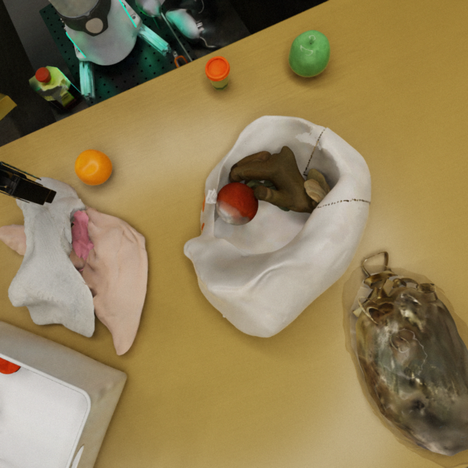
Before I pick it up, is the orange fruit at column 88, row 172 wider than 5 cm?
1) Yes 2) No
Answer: 1) Yes
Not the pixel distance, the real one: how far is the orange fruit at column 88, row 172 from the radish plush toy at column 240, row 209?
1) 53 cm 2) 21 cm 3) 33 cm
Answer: 3) 33 cm
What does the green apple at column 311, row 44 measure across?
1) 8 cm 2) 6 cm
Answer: 1) 8 cm
